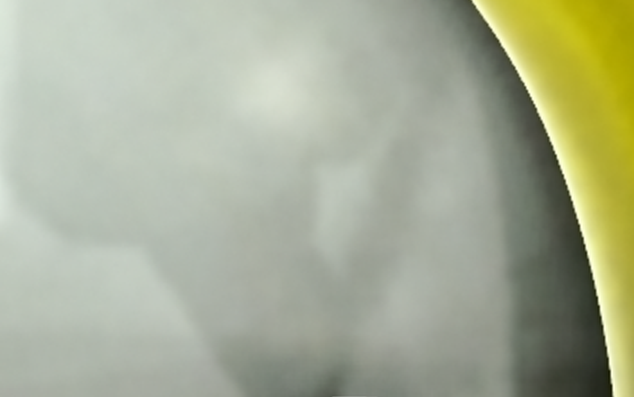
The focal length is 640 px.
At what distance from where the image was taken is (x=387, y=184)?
7.8cm

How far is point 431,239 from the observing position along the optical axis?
81 millimetres

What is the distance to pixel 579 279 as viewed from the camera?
8.3cm

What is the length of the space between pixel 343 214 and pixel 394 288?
0.039 ft

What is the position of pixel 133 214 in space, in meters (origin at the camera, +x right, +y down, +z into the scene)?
(-0.023, 0.002, 0.078)

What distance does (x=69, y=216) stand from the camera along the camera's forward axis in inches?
3.08

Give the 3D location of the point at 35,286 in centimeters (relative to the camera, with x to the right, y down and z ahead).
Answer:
(-3.6, 1.1, 8.1)

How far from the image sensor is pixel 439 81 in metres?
0.075

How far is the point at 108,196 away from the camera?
78mm

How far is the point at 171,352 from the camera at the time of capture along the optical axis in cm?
8.4

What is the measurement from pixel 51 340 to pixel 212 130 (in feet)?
0.118

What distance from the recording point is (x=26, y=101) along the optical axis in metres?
0.074

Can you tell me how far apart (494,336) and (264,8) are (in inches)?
2.01

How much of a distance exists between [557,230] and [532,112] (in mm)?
16

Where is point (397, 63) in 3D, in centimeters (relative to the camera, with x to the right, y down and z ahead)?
(0.9, -1.6, 7.4)

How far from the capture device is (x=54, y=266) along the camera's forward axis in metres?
0.080
